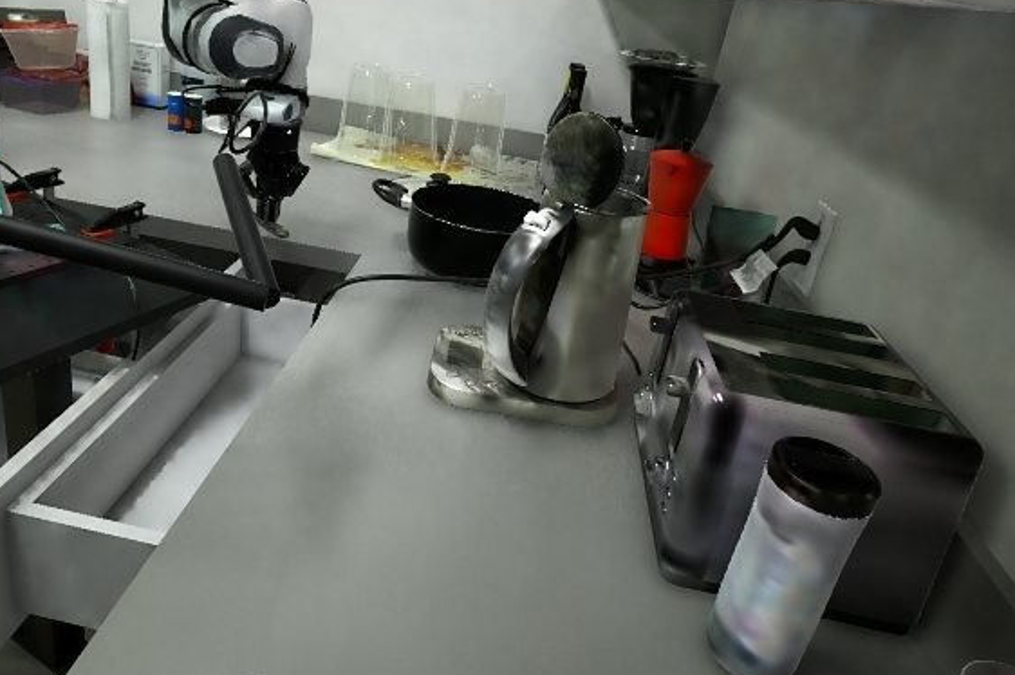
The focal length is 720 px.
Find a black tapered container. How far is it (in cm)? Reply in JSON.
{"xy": [678, 109], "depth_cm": 157.9}
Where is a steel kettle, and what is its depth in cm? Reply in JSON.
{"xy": [587, 296], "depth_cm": 77.5}
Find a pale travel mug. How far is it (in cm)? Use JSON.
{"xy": [782, 578], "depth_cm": 50.1}
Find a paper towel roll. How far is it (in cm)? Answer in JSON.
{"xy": [107, 62], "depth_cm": 170.6}
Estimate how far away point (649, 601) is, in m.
0.602
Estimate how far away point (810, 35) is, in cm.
116.9
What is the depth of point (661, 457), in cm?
66.7
